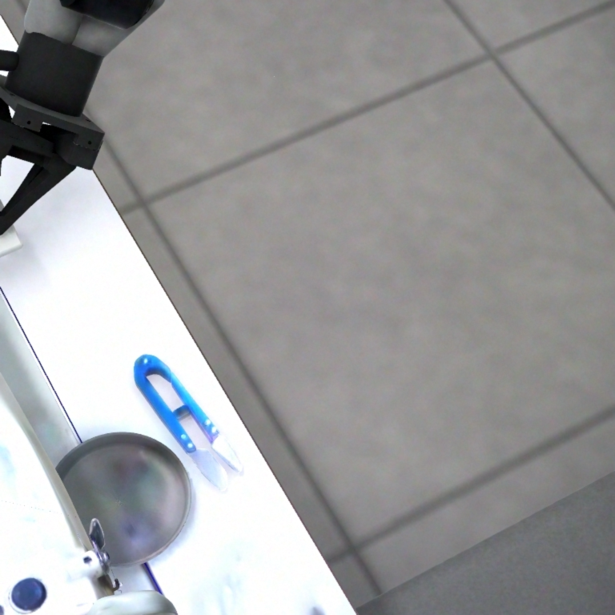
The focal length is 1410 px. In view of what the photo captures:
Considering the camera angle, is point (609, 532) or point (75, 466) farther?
point (609, 532)

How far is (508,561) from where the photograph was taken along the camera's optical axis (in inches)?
60.82

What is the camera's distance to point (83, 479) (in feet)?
3.197

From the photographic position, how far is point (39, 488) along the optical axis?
2.420 feet

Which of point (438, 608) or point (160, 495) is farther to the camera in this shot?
point (438, 608)

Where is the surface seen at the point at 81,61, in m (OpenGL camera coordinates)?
(-0.153, 0.166, -0.950)

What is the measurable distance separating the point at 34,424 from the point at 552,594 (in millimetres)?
737

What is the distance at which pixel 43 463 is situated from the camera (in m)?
0.767

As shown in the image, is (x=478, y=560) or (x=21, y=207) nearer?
(x=21, y=207)

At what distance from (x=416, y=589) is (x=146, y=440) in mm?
631

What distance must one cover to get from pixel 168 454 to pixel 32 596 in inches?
11.20

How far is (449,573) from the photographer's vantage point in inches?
60.59

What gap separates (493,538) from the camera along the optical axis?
157.4 cm

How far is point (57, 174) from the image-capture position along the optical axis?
3.231ft

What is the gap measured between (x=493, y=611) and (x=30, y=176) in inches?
30.43

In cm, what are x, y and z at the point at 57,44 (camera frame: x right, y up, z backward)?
(-16.8, 17.6, -94.2)

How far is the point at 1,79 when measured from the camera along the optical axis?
98.9 centimetres
